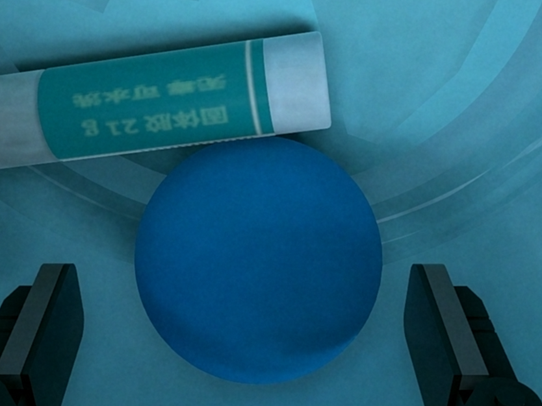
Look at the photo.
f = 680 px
The photo places the blue ball at pixel (266,213) at a depth of 14.4 cm.
Along the camera's viewing axis, the spot at (251,139) is 16.3 cm out.
In the depth comparison of the spot at (442,220) and the spot at (272,153), the closer one is the spot at (272,153).
Judging by eye, the spot at (338,336) is 15.4 cm from the camera.
In this image, the depth of the spot at (40,159) is roughly 16.4 cm.
